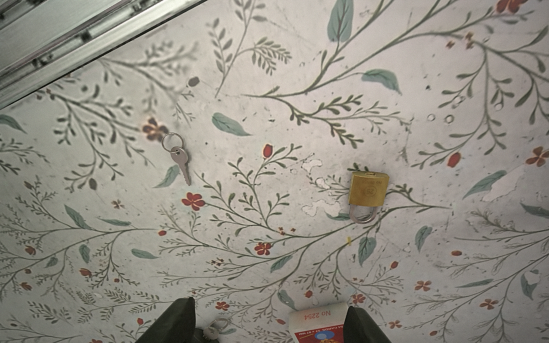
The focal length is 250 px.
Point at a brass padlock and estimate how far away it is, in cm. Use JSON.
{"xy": [369, 182], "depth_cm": 17.5}
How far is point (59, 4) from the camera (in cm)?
16.0
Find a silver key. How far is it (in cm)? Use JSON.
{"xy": [210, 331], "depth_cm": 26.1}
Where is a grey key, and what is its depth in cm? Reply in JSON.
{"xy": [180, 158], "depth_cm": 19.0}
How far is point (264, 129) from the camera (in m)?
0.180
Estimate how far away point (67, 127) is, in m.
0.193
